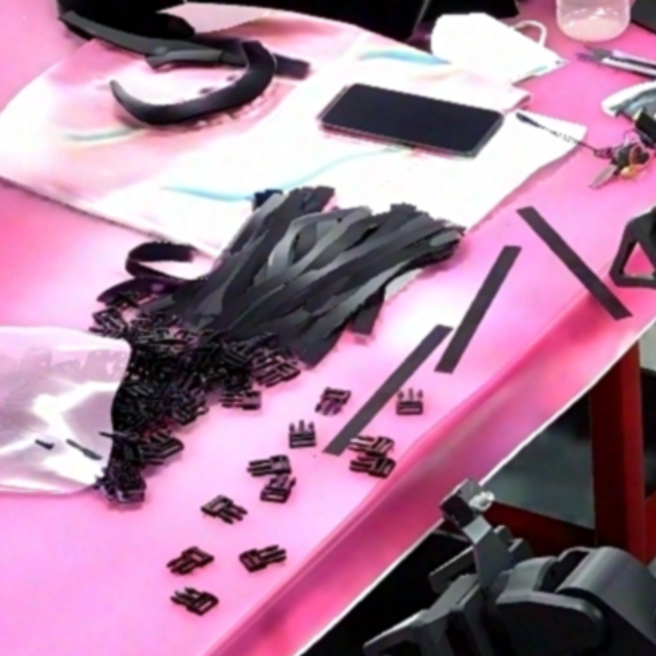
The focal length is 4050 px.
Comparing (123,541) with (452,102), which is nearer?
(123,541)

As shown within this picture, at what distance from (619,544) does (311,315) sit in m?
0.707

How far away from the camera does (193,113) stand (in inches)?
148.44

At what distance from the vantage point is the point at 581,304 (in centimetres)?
349.9

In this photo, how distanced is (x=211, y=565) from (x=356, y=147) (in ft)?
2.181

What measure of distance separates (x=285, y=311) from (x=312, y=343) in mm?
50

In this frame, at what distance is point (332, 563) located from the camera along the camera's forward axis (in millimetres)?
3207

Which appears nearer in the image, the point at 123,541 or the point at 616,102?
the point at 123,541

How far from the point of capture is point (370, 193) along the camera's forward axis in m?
3.677

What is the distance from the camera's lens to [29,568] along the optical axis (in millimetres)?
3209

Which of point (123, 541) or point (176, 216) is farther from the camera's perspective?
point (176, 216)

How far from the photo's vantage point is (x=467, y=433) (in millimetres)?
3357

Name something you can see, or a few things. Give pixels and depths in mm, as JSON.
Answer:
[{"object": "black smartphone", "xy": [414, 113], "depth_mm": 3769}, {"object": "clear water bottle", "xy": [582, 4], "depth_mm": 3875}, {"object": "black strip", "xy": [529, 216], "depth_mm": 3625}]

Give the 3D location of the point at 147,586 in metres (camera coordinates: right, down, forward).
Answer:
(-0.142, 0.202, 3.176)

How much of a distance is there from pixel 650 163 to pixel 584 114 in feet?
0.373

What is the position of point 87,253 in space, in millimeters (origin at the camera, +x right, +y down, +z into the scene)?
(-216, -67, 3628)

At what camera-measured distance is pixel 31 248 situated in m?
3.643

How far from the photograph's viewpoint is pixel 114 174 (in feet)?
12.177
